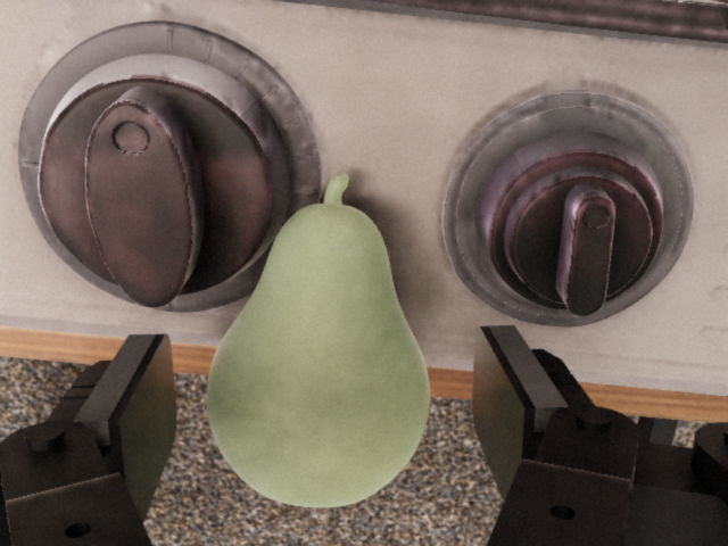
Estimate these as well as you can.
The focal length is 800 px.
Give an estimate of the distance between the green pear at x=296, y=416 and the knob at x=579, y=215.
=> 0.059m
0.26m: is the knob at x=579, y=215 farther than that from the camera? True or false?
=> false
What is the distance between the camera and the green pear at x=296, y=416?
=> 0.132m
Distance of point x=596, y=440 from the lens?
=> 0.106m
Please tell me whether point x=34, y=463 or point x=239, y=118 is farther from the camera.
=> point x=239, y=118
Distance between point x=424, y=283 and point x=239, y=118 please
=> 0.052m
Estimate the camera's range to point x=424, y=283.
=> 0.167m
